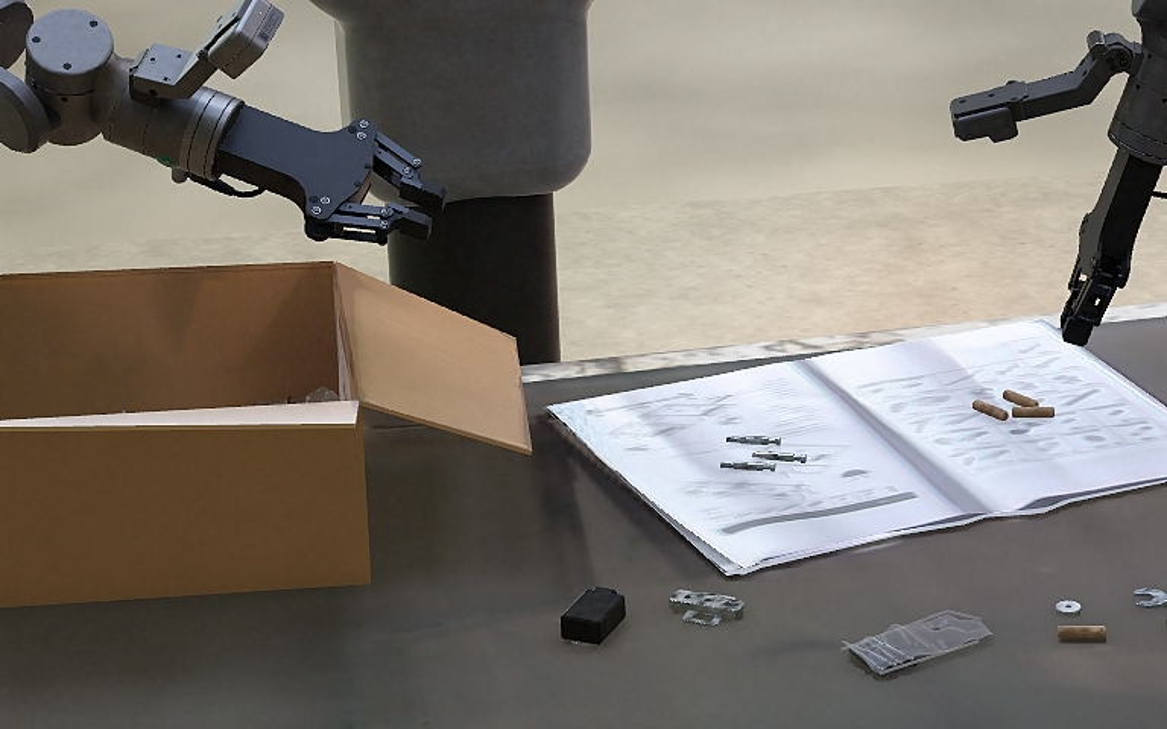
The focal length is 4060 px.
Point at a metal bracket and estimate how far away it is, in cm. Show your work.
Position in the image: (724, 603)
Edges: (668, 602), (735, 613)
Size in pixels = sqrt((735 - 668)**2 + (613 - 602)**2) = 68 px
Real size ~ 4.6 cm
Distance from the camera = focal length * real size / size in pixels = 4060 * 4.6 / 68 = 274.6 cm
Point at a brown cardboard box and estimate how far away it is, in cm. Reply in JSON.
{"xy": [177, 356], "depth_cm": 285.5}
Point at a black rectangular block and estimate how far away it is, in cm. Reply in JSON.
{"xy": [605, 617], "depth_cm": 258.6}
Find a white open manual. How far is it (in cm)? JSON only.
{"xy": [894, 457], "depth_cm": 281.4}
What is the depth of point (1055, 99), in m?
2.748
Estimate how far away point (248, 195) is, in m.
2.714
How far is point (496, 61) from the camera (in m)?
2.988
